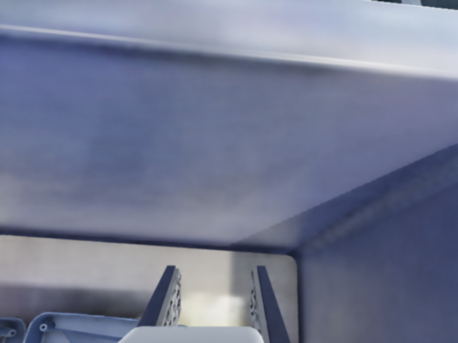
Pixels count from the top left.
Expressed in the hand's own frame, the displacement to pixel (21,289) is 22 centimeters left, 11 centimeters down and 17 centimeters forward.
Expressed in the hand's own frame, the displacement to pixel (290,175) is 4 centimeters right, 4 centimeters up and 5 centimeters forward.
Expressed in the hand's own frame, the displacement to pixel (71,137) is 8 centimeters left, 7 centimeters up and 3 centimeters forward.
